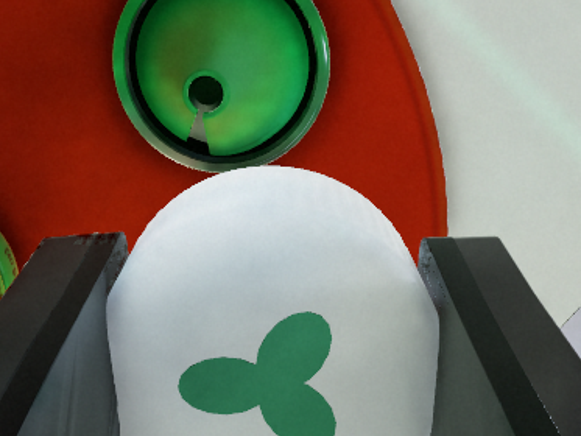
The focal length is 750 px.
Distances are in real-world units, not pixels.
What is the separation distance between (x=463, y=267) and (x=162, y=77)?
161 mm

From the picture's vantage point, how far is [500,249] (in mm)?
64

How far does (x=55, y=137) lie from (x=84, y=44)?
0.03 metres

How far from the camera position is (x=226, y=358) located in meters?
0.06

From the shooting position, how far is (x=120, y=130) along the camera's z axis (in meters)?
0.26

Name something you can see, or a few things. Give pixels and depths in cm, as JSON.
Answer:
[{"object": "small white bottle cap", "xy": [246, 382], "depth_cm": 6.1}, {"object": "green cone", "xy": [257, 87], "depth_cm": 20.6}]

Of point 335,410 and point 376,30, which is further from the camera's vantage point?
point 376,30

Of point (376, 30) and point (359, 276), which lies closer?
point (359, 276)

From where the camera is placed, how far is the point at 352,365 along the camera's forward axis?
0.06 m

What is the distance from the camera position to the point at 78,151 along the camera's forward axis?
0.26m

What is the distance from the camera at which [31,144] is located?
0.26 m

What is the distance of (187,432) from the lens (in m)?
0.06

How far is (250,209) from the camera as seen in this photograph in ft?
0.19

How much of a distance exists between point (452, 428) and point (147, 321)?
0.083 ft

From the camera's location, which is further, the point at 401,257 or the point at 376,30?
the point at 376,30

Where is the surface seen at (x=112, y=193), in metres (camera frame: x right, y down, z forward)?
(-0.063, -0.008, 0.265)

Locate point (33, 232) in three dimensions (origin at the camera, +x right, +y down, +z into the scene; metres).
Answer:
(-0.093, 0.005, 0.268)
